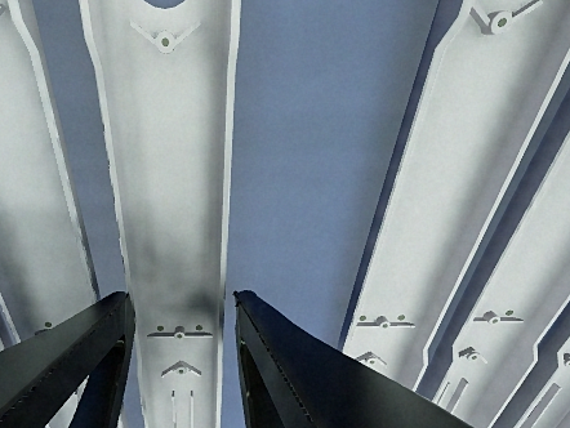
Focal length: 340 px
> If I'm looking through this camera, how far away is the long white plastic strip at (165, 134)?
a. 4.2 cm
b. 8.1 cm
b.
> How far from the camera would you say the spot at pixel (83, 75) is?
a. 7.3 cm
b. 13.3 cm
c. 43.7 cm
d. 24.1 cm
a.
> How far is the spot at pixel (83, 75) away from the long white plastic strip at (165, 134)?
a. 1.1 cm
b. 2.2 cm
b.
